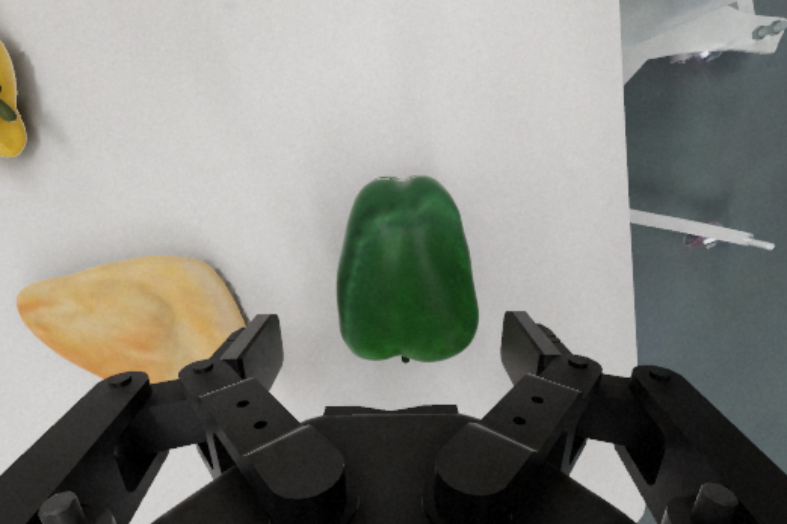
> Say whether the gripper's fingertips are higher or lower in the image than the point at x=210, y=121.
lower
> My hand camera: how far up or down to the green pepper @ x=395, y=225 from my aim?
0.035m up
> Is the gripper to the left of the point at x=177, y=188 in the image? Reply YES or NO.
NO
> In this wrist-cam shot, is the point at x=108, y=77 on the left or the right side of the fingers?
left
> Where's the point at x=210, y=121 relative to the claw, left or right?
left
